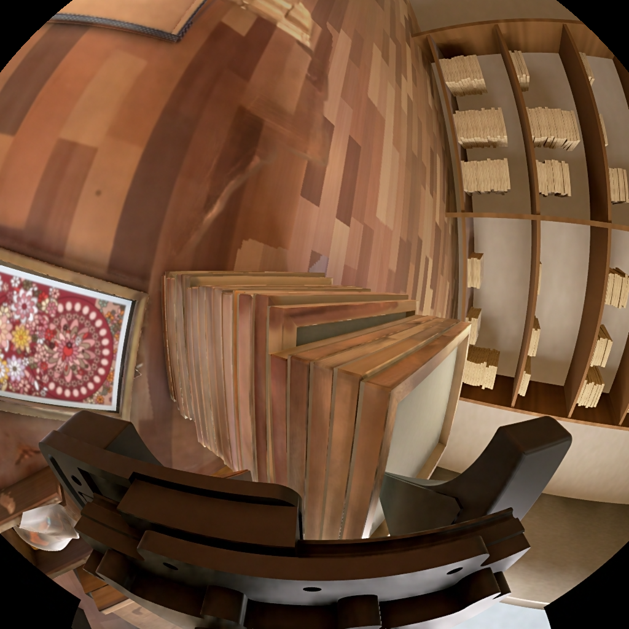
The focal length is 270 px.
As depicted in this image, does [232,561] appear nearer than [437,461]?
Yes

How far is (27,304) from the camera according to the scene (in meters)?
0.169

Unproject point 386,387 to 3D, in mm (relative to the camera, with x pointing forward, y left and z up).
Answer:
(99, -28, -28)

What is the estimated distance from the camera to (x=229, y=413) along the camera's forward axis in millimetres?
198

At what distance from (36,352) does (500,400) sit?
194.5 centimetres

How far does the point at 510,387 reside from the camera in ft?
4.763

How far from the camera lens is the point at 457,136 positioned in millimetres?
1069

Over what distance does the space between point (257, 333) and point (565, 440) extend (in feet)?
0.502

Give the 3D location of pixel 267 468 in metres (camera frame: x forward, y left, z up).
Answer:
(0.167, 0.033, -0.107)

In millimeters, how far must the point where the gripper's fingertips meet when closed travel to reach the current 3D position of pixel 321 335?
96

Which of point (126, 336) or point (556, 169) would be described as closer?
point (126, 336)

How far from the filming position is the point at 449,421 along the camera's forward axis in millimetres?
276

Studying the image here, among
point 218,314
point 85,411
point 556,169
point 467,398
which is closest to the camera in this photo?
point 85,411

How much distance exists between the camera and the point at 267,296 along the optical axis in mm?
153

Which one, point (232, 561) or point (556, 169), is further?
point (556, 169)

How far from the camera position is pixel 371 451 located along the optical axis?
10.4 centimetres

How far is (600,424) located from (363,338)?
190.1cm

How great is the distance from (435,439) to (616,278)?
1.459m

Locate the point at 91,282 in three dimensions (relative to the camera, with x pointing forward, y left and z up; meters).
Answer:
(0.219, 0.234, 0.033)

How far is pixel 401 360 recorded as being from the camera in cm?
13.4

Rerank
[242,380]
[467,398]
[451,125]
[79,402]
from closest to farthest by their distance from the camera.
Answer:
1. [242,380]
2. [79,402]
3. [451,125]
4. [467,398]

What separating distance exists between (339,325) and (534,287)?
54.97 inches

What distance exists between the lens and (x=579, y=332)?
1.128m

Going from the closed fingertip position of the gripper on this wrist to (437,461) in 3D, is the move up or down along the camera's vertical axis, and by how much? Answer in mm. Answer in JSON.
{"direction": "down", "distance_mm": 65}

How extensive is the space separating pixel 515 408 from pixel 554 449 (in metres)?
1.765

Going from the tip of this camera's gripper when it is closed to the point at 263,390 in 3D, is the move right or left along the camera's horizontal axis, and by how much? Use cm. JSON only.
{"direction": "left", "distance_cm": 3.1}

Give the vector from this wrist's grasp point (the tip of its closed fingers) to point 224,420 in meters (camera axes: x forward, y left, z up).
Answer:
(0.065, 0.074, 0.009)
